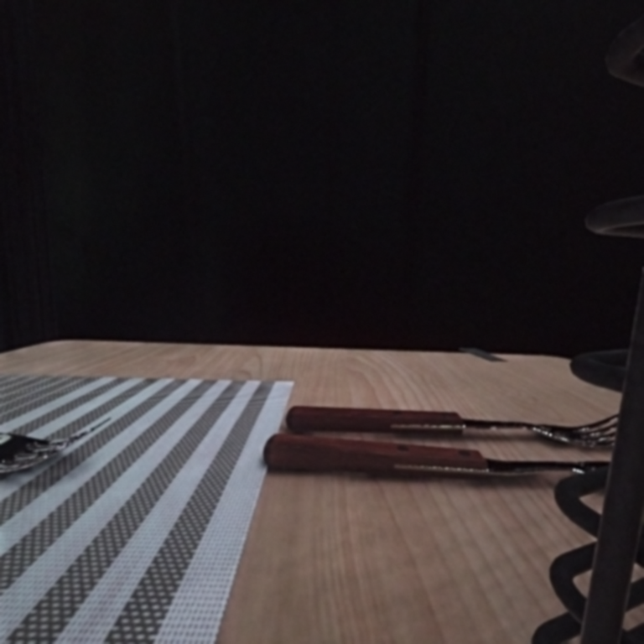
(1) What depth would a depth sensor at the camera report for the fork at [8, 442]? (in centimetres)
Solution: 15.9
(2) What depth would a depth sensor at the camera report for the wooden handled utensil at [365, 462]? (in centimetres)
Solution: 15.5
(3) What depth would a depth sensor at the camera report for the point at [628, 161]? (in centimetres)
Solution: 103.4
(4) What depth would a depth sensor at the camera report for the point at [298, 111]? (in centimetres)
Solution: 113.8
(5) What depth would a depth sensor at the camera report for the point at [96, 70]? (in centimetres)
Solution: 118.3
